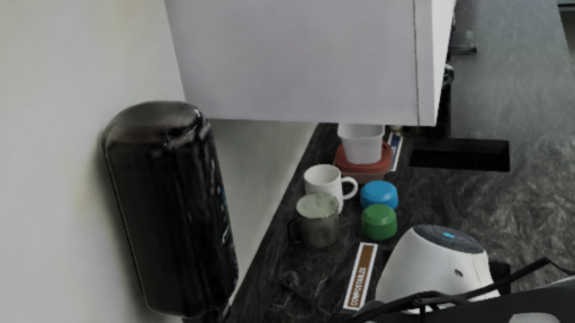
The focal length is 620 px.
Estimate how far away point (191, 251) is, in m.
0.67
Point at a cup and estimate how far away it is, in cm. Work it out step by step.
Pixel: (311, 206)
Edge pixels: (313, 192), (313, 246)
Size in pixels = 246 - 192 = 54 px
Actual size: about 11.1 cm
Distance from the camera = focal length * actual size / size in pixels = 620 * 11.1 / 54 = 127.4 cm
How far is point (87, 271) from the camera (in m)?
0.66
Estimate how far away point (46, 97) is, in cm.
59.3
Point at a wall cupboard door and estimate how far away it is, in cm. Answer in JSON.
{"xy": [432, 37], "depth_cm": 70.4}
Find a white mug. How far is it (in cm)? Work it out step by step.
Pixel: (324, 181)
Edge pixels: (305, 171), (350, 197)
Size in pixels = sqrt((350 - 305)^2 + (197 - 171)^2) = 52 px
Actual size: about 11.3 cm
Distance from the camera = focal length * actual size / size in pixels = 620 * 11.3 / 52 = 134.7 cm
